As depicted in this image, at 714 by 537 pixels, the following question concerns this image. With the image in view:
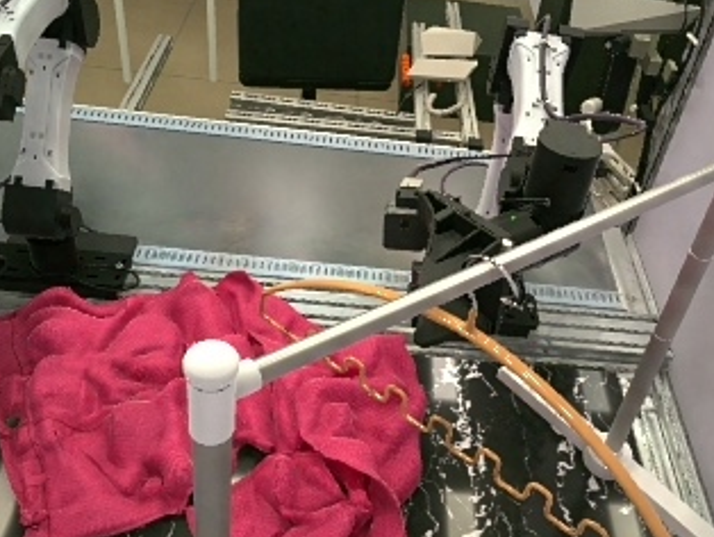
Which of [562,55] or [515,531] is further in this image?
[515,531]

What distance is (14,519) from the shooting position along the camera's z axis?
2.908 feet

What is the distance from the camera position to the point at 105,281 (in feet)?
3.721

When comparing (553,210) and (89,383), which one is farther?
(89,383)

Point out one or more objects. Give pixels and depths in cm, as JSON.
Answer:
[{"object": "orange hanger", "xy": [631, 483], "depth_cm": 52.8}]

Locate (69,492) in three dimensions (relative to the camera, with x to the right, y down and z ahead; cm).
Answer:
(-32.1, 25.1, 89.6)

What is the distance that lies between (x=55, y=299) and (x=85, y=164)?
387mm

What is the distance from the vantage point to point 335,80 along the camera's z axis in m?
2.286

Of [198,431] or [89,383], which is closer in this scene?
[198,431]

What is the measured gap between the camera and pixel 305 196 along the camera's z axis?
137.5cm

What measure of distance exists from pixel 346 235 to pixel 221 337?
1.115 feet

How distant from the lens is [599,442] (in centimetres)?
53.4

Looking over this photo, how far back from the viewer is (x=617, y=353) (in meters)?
1.157

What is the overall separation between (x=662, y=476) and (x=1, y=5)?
3.268 feet

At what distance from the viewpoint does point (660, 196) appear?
0.605 metres

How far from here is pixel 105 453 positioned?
0.946 m

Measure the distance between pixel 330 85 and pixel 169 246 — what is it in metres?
1.208

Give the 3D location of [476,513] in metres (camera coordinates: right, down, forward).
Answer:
(0.145, 0.296, 0.932)
